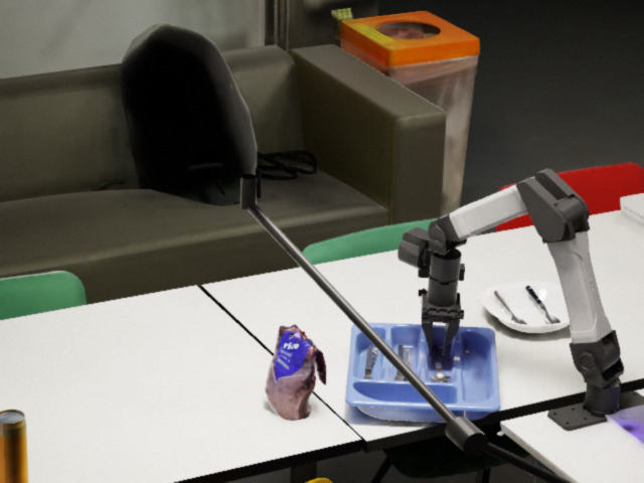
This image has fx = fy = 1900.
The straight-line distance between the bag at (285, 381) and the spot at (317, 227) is 6.1 feet.
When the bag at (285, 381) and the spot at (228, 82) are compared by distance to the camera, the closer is the bag at (285, 381).
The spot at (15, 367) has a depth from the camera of 12.1 feet.
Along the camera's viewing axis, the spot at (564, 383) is 12.0 feet out.
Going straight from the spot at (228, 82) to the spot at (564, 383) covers 6.8 feet.
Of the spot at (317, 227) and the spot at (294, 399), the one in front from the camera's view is the spot at (294, 399).
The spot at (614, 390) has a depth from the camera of 11.4 feet.
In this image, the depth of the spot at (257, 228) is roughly 17.2 feet.
